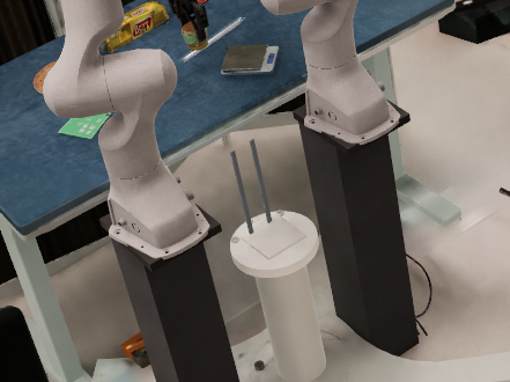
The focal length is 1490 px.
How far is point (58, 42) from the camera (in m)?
3.674
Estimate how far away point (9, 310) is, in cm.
255.5
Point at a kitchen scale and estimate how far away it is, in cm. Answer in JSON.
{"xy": [236, 53], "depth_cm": 350.1}
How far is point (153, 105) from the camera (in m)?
2.870
